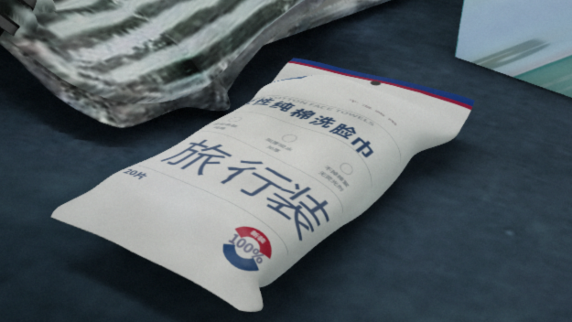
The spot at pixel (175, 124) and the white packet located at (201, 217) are 148 mm apart.
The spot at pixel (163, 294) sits 339 mm from the camera.
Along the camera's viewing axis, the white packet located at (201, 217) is 321 mm out.
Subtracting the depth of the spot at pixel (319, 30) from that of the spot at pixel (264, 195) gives -250 mm.
